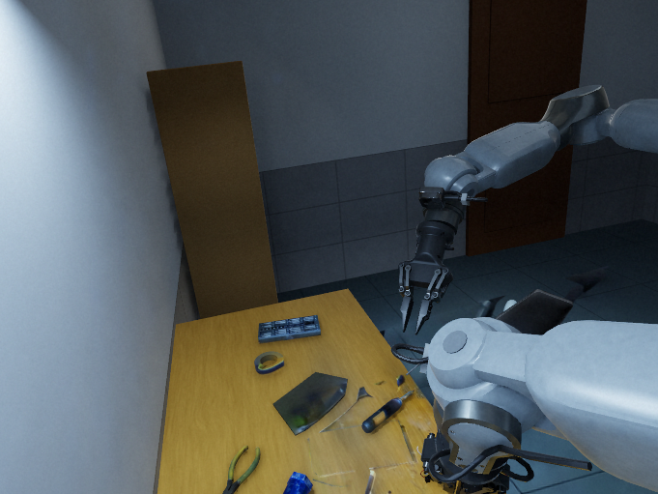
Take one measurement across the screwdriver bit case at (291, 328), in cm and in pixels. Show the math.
True span: about 15.0 cm
Endpoints: (258, 333), (319, 325)
Span in the image = sqrt((319 - 258)^2 + (333 - 325)^2) = 62 px
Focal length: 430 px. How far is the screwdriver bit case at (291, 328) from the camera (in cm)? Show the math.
Distance = focal length * true span / span in the image = 430 * 15.0 / 62 = 104.0 cm
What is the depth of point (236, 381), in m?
0.906
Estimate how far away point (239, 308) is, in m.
1.650
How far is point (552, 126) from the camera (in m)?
0.870
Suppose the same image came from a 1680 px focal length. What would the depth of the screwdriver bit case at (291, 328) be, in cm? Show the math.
Distance = focal length * true span / span in the image = 1680 * 15.0 / 62 = 406.5 cm
